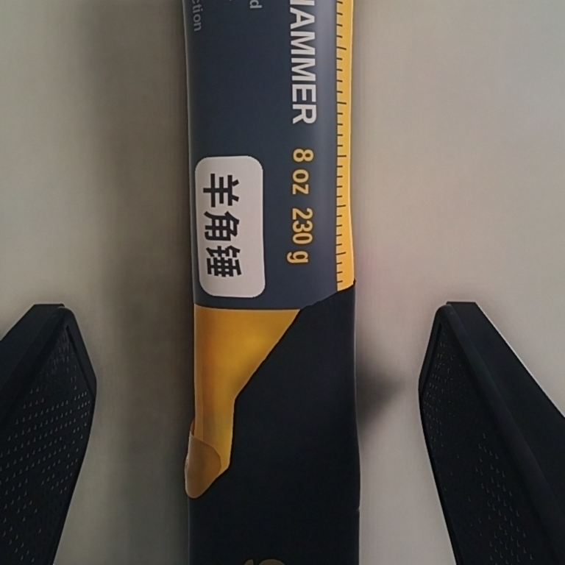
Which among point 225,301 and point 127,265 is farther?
point 127,265

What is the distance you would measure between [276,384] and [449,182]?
0.047 metres

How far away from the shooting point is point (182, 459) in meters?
0.115

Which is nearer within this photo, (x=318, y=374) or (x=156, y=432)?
(x=318, y=374)

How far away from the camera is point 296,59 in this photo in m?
0.078

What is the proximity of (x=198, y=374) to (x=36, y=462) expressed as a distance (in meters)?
0.026

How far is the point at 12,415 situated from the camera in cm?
7.2

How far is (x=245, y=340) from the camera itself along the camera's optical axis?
0.285ft

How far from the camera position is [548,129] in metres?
0.100

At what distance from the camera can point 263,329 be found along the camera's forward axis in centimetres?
8.6

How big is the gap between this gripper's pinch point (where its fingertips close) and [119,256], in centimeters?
3.1

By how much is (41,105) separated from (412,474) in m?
0.096

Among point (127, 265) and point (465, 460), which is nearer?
point (465, 460)

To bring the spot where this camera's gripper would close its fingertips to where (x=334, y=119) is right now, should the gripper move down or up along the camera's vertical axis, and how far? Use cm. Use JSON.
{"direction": "up", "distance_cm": 3.3}

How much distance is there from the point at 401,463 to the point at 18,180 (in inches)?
3.49

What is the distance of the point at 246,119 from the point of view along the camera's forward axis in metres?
0.080

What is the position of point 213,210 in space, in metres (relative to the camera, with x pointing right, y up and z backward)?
(-0.010, 0.010, -0.084)

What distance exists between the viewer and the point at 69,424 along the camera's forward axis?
9.1 cm

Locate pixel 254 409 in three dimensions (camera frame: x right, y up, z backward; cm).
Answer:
(-0.4, -1.9, -8.9)

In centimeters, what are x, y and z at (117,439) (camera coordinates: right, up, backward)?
(-3.2, -3.1, -11.4)

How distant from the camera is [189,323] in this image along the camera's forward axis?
10.9cm

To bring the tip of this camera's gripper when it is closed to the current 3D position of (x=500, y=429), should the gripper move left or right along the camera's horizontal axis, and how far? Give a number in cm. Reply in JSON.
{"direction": "right", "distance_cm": 3.0}

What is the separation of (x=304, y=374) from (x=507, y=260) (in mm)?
45

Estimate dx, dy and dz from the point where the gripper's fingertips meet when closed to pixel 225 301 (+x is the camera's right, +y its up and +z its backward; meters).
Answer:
(-0.004, 0.007, 0.011)

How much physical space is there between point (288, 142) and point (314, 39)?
0.014m
